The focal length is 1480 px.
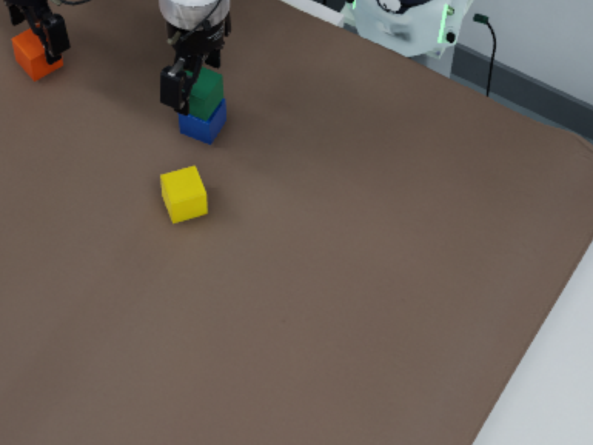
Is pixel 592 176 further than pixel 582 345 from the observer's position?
Yes

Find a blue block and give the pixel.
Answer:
[197,133]

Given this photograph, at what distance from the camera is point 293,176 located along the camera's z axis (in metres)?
2.009

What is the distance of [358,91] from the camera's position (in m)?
2.092

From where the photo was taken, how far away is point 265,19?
7.102 ft

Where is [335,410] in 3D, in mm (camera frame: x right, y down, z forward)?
(47, 231, 1825)

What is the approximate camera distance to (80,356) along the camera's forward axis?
6.087 ft

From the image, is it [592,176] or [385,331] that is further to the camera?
[592,176]

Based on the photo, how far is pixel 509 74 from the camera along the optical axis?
2.984 meters

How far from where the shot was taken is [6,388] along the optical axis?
1827mm

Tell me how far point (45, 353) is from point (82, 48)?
1.628ft

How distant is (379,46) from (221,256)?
42.1 centimetres

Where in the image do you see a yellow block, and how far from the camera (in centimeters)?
[185,187], 194.0 centimeters

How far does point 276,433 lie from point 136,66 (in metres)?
0.604

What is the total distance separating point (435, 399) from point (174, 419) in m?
0.322

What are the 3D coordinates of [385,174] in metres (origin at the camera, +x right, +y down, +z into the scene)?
(0.122, -0.065, 2.015)

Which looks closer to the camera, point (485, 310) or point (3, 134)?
point (485, 310)

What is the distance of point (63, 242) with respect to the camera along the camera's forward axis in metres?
1.946

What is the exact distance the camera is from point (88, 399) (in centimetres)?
182.4
